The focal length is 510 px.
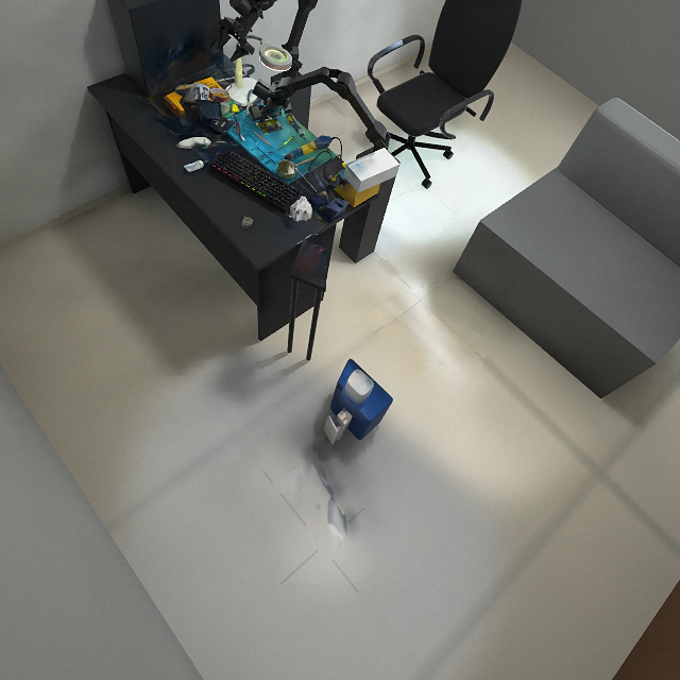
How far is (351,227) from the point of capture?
2603 mm

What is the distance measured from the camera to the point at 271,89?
6.689 feet

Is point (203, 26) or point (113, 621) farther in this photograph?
point (203, 26)

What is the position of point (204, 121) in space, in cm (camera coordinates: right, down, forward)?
(-58.4, -94.1, 219.0)

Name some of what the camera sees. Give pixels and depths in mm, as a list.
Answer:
- black office chair (480, 44): 2665 mm
- white magnifier lamp (272, 53): 2023 mm
- dark blue soldering iron stand (327, 206): 1990 mm

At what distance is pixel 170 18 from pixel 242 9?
327mm

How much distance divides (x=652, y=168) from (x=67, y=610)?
8.898 ft

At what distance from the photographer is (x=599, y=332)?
232.3 cm

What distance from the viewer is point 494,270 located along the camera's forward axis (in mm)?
2585

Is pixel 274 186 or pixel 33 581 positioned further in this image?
pixel 274 186

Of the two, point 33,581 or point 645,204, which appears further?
point 645,204

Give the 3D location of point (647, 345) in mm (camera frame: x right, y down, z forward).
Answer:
(1355, 26, 2238)

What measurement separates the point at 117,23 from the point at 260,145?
729 mm

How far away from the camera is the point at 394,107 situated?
278.3cm

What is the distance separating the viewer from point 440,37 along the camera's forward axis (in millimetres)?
2820

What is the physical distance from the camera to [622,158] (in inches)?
94.47

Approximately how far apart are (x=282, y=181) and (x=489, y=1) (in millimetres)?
1516

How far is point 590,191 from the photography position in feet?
8.57
